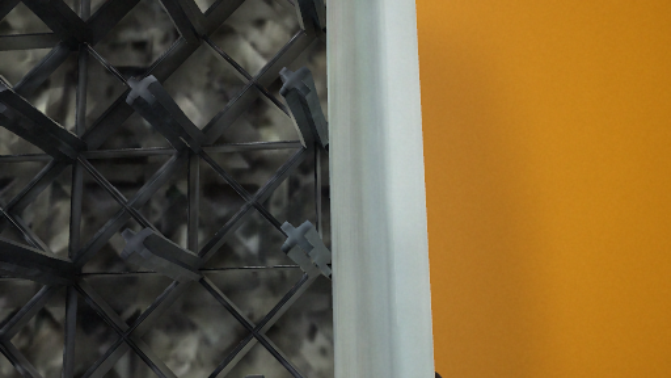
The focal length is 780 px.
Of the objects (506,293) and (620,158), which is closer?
(620,158)

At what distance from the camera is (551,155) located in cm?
17.4

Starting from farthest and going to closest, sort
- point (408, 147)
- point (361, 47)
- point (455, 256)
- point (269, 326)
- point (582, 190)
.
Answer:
point (269, 326) → point (455, 256) → point (582, 190) → point (361, 47) → point (408, 147)

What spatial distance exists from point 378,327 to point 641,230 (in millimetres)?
63

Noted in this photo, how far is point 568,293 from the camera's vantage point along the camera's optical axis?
0.165 metres

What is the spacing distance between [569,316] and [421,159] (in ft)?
0.279

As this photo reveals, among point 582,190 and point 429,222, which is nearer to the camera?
point 582,190

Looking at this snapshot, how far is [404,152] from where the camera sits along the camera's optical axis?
0.095 metres

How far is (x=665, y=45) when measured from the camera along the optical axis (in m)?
0.140

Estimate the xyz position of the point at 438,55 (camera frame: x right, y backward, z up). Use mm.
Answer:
(31, -234, 40)

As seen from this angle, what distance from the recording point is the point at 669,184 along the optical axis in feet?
0.451

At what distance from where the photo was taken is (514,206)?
0.617 ft

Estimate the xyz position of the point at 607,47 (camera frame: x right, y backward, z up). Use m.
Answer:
(0.054, -0.156, 0.028)

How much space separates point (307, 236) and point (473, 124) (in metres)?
0.076

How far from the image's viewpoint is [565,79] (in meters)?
0.169

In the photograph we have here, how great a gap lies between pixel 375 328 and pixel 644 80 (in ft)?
0.240

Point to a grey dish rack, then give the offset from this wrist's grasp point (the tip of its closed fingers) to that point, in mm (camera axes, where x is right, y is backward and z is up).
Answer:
(59, 274), offset (-112, -199, -3)

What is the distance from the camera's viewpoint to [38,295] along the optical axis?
325 millimetres
